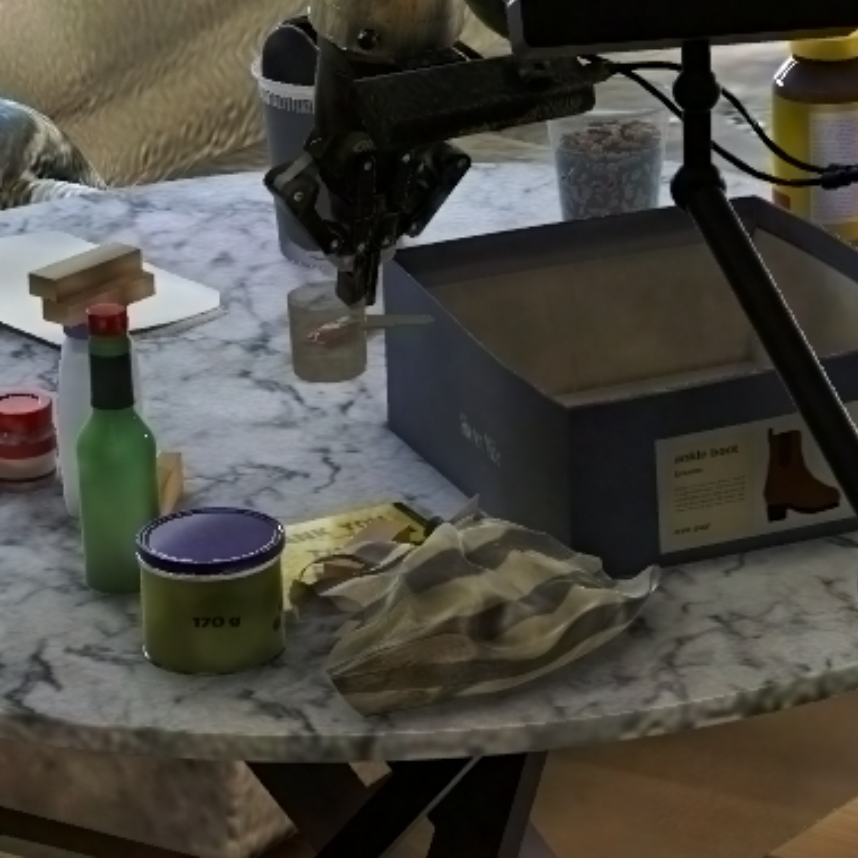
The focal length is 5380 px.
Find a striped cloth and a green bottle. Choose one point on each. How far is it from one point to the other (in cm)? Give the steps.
Striped cloth: at (449, 644), depth ≈ 306.6 cm
Green bottle: at (112, 469), depth ≈ 321.9 cm
Gap in the image plane ≈ 23.0 cm
Depth gap = 321.9 - 306.6 = 15.3 cm
Distance = sqrt(gap in the image plane^2 + depth gap^2) = sqrt(23.0^2 + 15.3^2) = 27.6 cm
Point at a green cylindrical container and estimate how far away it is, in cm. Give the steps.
Position in the image: (254, 628)
Edge pixels: (143, 618), (282, 611)
Size in the image = sqrt((282 - 143)^2 + (618 - 611)^2) = 139 px
Physical size ≈ 8.1 cm
Distance = focal length * physical size / size in the image = 5380 * 8.1 / 139 = 313.5 cm
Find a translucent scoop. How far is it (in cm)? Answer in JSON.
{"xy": [320, 318], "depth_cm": 312.2}
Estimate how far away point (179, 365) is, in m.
3.63
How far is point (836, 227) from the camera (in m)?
3.81
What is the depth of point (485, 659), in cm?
307.7
